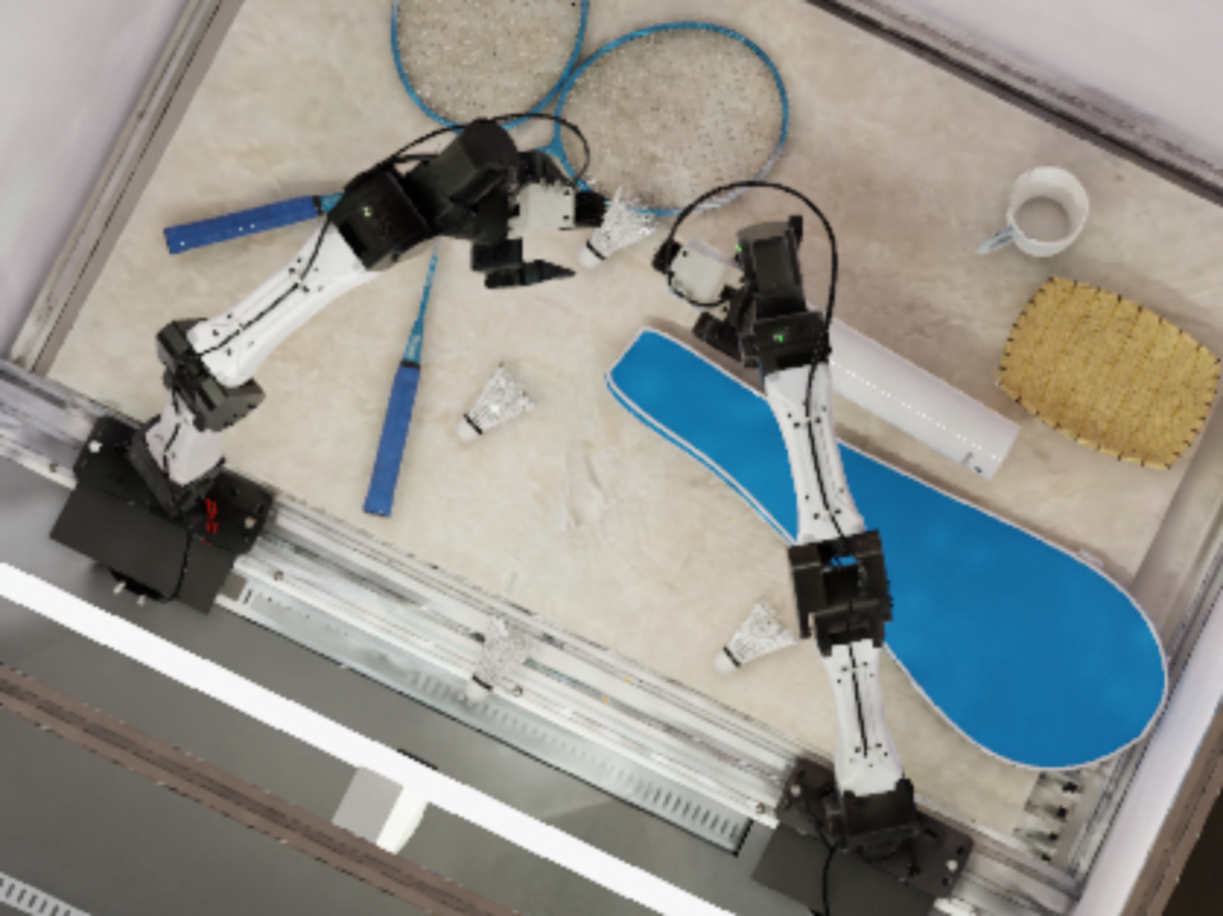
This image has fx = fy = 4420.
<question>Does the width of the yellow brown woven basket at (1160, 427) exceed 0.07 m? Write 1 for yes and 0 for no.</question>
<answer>1</answer>
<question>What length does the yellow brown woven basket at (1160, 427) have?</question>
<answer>0.22 m end to end.</answer>
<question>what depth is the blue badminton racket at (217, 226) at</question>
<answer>Approximately 4.56 m.</answer>
